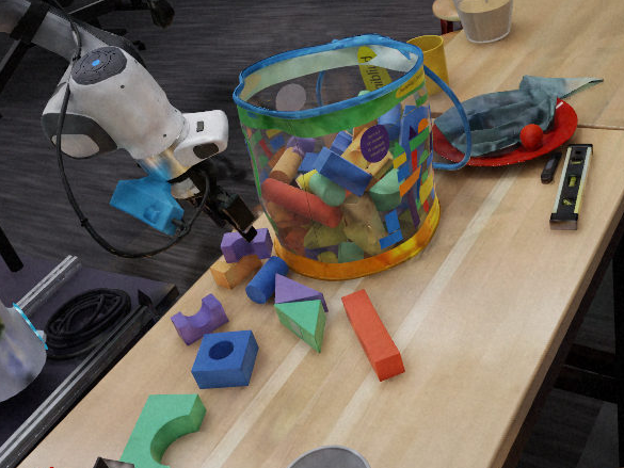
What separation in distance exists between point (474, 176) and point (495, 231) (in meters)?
0.170

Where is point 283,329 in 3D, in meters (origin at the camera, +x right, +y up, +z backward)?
(-0.044, -0.145, -1.126)

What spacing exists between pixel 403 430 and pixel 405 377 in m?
0.085

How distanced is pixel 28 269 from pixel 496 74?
3.618ft

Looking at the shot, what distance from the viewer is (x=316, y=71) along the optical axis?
1.282 m

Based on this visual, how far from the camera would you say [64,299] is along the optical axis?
150.5cm

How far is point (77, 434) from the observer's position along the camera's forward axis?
106.1 cm

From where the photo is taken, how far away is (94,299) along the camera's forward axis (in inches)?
57.79

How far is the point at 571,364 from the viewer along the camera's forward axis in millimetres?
1803

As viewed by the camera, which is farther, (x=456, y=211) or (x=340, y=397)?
(x=456, y=211)

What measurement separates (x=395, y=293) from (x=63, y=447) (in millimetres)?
525

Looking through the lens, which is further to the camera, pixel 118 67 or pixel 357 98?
pixel 357 98

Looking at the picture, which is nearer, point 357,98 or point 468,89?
point 357,98

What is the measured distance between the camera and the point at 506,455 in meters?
0.889

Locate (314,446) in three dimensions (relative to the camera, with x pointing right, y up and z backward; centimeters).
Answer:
(0.3, -26.7, -93.6)

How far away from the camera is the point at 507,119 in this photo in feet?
4.624

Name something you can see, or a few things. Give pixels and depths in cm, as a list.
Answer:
- toy block container [356,179]: 107.7 cm
- blue square block [227,348]: 109.2 cm
- green triangle block [310,319]: 107.1 cm
- green arch block [146,456]: 94.4 cm
- long red block [353,305]: 107.3 cm

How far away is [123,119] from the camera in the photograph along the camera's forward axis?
91.7cm
